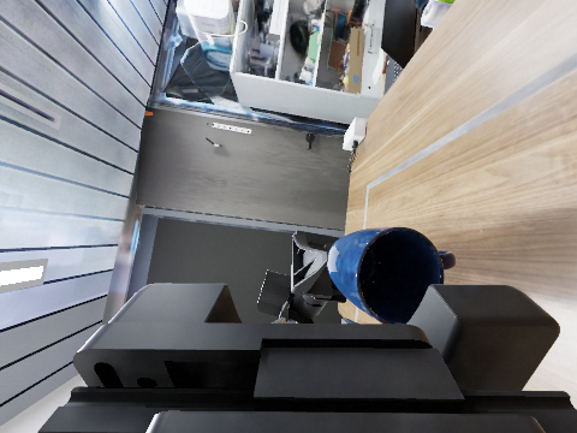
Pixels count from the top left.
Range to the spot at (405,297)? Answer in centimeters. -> about 22.6 centimeters
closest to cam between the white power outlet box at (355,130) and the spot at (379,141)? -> the spot at (379,141)
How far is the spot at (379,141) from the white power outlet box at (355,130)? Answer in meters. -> about 0.157 meters
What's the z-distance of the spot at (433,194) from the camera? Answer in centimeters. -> about 40.9 centimeters
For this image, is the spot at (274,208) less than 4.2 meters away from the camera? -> yes
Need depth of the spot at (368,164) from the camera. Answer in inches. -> about 30.3 inches
